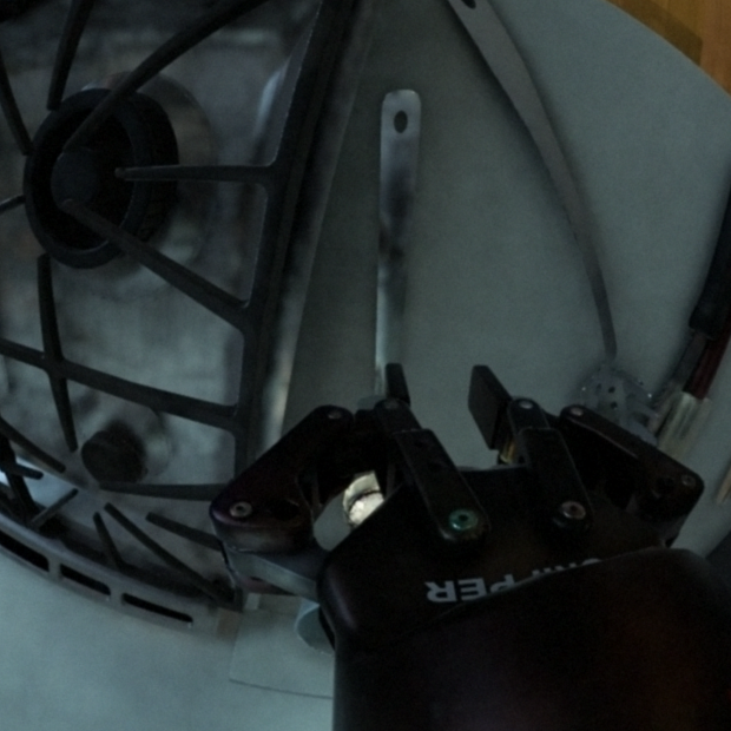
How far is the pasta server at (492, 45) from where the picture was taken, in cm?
About 13.7 cm.

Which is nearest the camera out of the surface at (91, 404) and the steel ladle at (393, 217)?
The steel ladle at (393, 217).

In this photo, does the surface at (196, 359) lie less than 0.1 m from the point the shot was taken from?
No.

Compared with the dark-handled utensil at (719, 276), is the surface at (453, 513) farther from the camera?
No.

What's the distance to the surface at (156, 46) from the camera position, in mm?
About 161 mm.

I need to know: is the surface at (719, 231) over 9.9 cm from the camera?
Yes.

